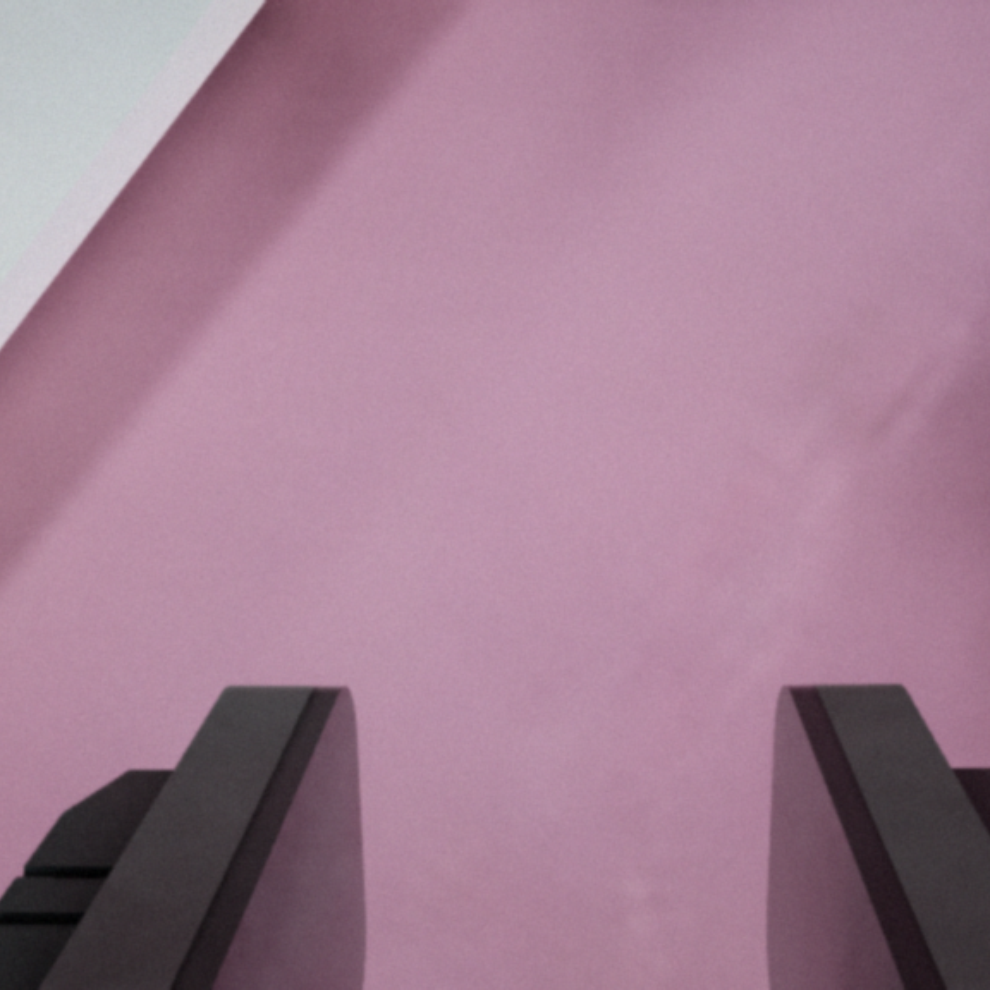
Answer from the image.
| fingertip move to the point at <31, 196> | Left by 5cm / up by 3cm / forward by 6cm. |
